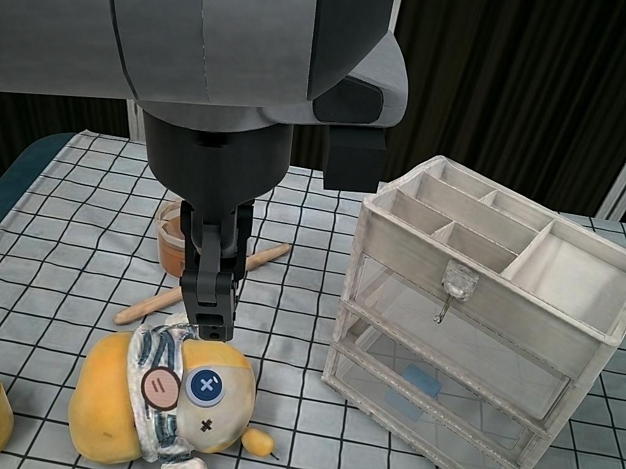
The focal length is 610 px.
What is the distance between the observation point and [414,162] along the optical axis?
53.87 inches

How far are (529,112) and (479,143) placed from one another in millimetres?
122

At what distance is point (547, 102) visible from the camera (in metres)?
1.195

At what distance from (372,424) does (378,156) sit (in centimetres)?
41.9

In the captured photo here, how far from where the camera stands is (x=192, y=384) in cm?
51.9

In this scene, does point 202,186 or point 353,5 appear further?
point 202,186

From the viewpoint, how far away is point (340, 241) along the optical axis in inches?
32.24

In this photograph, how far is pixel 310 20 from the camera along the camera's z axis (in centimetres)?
13.5

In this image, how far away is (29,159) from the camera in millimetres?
869

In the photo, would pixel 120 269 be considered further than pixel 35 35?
Yes

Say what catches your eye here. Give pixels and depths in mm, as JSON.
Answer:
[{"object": "yellow plush toy", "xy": [168, 370], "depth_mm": 518}, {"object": "wooden stick", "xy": [131, 316], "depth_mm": 668}]

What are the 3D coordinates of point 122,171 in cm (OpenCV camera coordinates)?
(-27.4, -9.1, 87.3)

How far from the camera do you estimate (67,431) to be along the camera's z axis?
1.881ft

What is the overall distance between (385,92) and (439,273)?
24.6 centimetres

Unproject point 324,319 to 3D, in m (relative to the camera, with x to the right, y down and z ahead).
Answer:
(0.014, 0.100, 0.715)

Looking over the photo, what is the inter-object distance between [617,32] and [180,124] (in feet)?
3.487

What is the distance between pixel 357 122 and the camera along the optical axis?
27.2 centimetres
